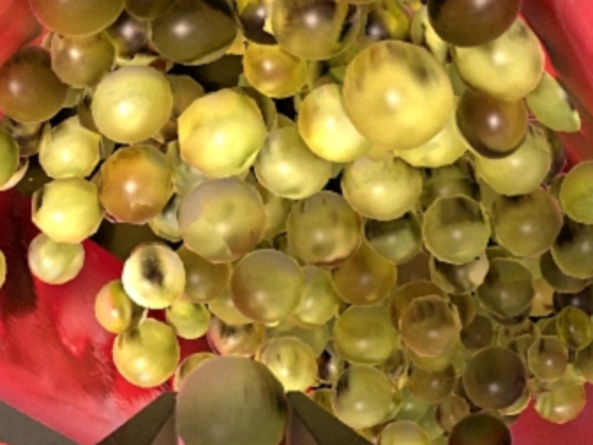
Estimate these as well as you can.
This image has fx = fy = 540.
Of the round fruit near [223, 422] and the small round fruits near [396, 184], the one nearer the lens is the round fruit.
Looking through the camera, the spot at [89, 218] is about 20.7 cm away.
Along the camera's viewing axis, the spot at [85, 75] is 17.5 cm out.
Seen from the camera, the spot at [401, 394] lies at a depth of 29.2 cm.
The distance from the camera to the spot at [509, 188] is 19.3 cm.
